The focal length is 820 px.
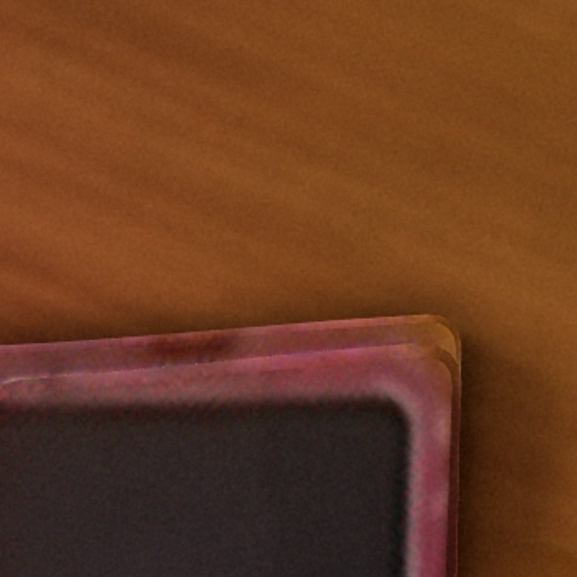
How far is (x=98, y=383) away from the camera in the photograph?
11.1 cm

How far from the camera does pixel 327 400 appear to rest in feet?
0.374

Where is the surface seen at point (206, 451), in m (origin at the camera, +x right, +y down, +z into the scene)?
(-0.011, 0.023, 0.111)

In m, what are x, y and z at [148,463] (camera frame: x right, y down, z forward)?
(-0.019, 0.024, 0.110)

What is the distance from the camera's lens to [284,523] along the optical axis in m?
0.112

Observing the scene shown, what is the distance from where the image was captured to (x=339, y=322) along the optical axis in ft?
0.390

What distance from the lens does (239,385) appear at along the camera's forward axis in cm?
11.2

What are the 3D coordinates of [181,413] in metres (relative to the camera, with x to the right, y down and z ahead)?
(-0.015, 0.017, 0.111)

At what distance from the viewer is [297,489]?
11.3 centimetres

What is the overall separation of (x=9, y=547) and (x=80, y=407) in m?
0.022

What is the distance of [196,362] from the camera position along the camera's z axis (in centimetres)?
11.5

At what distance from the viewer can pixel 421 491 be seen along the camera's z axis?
115 millimetres

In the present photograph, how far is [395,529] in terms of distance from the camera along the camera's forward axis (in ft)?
0.375

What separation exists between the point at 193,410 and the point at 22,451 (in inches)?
0.96
